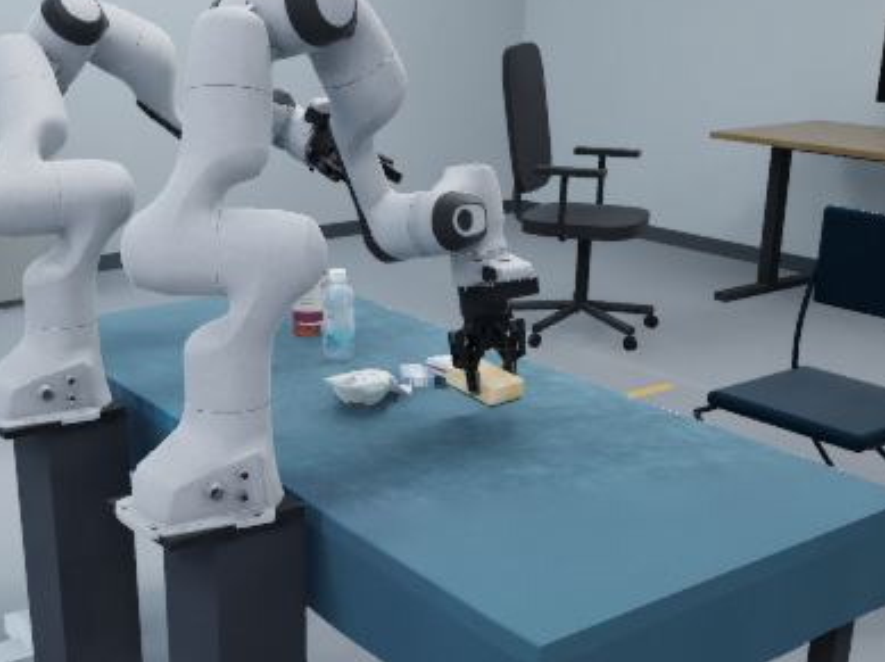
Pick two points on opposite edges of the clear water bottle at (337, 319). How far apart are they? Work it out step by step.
Actual size ≈ 13.8 cm
Edges: (337, 282), (337, 358)
Size in the image = 358 − 282 = 76 px
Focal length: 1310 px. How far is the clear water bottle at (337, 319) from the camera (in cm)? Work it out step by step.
Distance = focal length × actual size / size in the image = 1310 × 13.8 / 76 = 237.9 cm
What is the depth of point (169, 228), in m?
1.582
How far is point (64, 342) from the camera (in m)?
2.029
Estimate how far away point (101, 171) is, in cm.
199.1
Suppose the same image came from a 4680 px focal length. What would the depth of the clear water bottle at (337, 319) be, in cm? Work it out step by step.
Distance = focal length × actual size / size in the image = 4680 × 13.8 / 76 = 849.8 cm
